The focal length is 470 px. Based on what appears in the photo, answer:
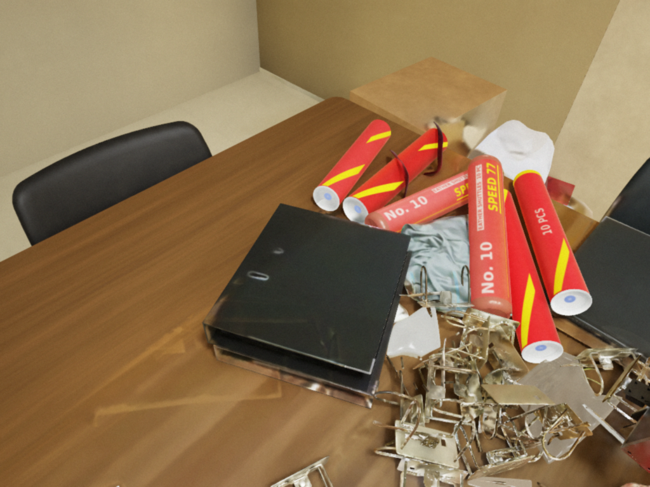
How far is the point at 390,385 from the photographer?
2.695 feet

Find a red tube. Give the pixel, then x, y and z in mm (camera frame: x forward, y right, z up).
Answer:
(532, 207), at (1060, 468, 81)

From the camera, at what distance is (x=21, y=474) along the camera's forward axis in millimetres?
699

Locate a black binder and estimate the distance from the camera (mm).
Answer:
[314, 317], 785 mm

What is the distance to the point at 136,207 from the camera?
111.9 cm

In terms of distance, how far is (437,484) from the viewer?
0.679m

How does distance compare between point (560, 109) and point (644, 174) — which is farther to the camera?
point (560, 109)

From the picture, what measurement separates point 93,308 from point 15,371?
162 mm

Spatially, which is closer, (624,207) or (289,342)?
(289,342)

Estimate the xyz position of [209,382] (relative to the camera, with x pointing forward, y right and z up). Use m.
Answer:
(0.812, -0.200, -0.240)

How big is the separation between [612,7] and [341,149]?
1209mm

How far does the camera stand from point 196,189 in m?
1.174

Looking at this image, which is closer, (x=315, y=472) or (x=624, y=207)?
(x=315, y=472)

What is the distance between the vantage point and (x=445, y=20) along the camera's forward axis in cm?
215.7

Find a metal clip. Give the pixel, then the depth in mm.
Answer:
[503,399], 698 mm

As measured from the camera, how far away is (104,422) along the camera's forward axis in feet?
2.483

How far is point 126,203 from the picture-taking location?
3.694 feet

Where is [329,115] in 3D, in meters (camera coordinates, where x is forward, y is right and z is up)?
(1.445, 0.013, 0.395)

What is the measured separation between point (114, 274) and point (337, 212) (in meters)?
0.510

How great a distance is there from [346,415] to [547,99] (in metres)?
1.788
